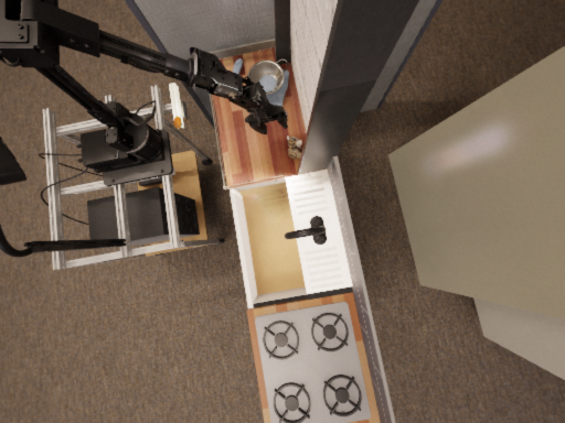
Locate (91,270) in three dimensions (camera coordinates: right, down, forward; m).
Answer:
(-0.993, 0.306, 1.150)

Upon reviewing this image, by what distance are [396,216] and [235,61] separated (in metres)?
0.949

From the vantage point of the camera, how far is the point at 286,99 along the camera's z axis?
63.0 cm

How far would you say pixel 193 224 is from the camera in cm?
91.3

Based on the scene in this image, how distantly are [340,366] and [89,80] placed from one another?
71.78 inches

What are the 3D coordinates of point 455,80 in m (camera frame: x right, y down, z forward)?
(0.891, -0.675, 1.144)

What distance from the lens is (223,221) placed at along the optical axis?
113.7 cm

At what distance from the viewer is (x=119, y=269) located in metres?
1.142

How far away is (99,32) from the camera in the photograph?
290 millimetres

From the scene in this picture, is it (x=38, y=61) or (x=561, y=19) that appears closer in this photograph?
(x=38, y=61)

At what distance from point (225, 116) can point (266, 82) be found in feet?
0.493

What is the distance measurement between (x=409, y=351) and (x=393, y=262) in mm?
409

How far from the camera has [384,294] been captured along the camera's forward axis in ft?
3.467

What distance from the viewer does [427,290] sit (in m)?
1.048

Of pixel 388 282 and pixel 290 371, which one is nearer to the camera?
pixel 290 371

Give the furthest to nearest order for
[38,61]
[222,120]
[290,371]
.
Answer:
[222,120], [290,371], [38,61]

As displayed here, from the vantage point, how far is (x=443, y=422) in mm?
988
